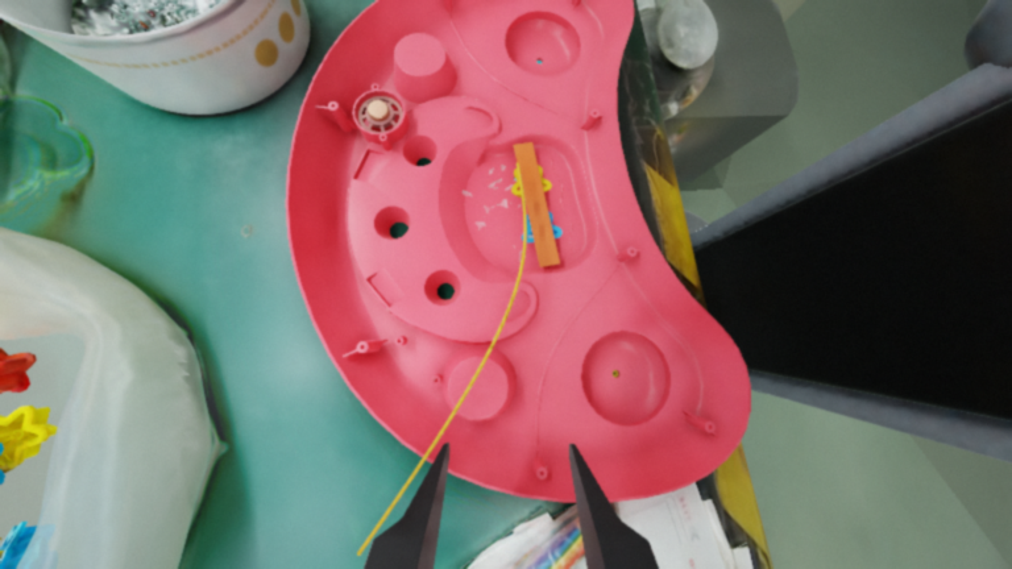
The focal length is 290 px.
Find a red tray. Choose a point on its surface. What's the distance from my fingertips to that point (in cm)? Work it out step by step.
Where the fingertips would meet: pixel (509, 444), depth ~ 10.9 cm
Red tray: pixel (674, 389), depth ~ 17.5 cm
Ahead = object depth - fingertip depth = 17.5 - 10.9 = 6.6 cm
Right of the fingertips ~ 9.9 cm
Down from the fingertips ~ 0.3 cm
Straight-line distance = sqrt(ahead**2 + right**2 + down**2) = sqrt(6.6**2 + 9.9**2 + 0.3**2) = 11.9 cm
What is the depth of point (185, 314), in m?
0.169
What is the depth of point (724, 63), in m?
0.642
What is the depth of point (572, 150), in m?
0.197
